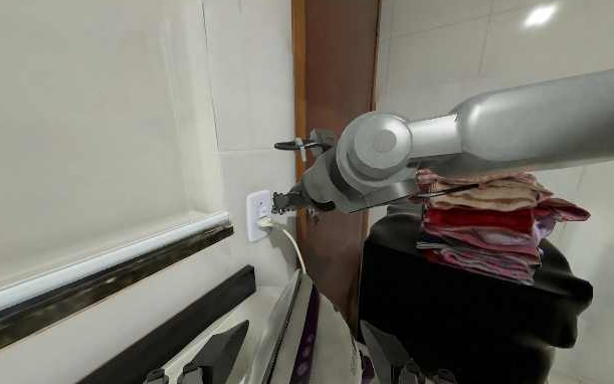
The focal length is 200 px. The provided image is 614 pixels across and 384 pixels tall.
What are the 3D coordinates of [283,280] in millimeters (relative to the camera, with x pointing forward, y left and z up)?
(630, 73, -285)

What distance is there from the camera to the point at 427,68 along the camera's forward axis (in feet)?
3.578

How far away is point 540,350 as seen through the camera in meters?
0.311

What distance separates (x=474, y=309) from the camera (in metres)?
0.330

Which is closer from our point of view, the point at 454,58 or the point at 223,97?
the point at 223,97

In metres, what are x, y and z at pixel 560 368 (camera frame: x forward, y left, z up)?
(1.071, -1.402, -0.976)

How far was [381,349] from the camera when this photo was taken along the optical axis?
10.9 centimetres

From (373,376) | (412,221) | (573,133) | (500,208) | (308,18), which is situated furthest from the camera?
(308,18)

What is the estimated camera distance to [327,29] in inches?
26.22

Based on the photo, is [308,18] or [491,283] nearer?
[491,283]

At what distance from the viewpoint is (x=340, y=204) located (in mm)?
268

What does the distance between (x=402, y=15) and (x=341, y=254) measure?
54.95 inches

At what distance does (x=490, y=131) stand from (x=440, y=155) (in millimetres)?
41

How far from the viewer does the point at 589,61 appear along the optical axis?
2.653 feet

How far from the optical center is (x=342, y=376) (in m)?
0.182

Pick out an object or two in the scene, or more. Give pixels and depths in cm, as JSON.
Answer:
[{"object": "white wall socket", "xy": [252, 234], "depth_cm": 47.2}, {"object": "folded lavender garment", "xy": [547, 224], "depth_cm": 28.4}]

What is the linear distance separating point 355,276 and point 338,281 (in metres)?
0.412

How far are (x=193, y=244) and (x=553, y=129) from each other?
0.471 meters
